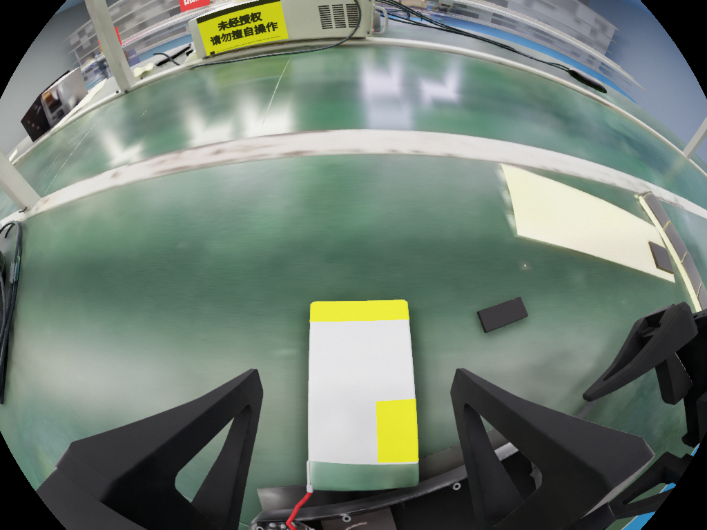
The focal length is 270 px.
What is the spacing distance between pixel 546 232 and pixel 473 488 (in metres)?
0.22

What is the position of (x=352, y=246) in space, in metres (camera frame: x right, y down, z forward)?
(-0.001, -0.014, 0.194)

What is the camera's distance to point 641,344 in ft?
0.32

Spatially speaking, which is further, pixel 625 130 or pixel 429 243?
pixel 625 130

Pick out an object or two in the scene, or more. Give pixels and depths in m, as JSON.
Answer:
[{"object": "white battery pack", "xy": [367, 355], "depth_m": 0.137}, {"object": "cream paper sheet", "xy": [579, 231], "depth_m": 0.206}]

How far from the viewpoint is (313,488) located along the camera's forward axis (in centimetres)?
10.2

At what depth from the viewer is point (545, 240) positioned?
0.652 ft

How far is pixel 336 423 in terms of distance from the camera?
119mm

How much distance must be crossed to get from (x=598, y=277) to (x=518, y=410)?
23.3 centimetres

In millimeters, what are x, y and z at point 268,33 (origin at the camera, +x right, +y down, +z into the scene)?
(-190, -520, 426)

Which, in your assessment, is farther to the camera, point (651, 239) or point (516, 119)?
point (516, 119)

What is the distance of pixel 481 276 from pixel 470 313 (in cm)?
3.2

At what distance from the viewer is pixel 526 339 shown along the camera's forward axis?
15.9 cm

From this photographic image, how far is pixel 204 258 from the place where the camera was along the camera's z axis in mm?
188

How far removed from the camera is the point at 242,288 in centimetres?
17.7

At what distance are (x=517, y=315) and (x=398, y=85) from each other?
0.37 meters

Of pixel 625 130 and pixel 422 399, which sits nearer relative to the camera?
pixel 422 399

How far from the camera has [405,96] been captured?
32.9 centimetres
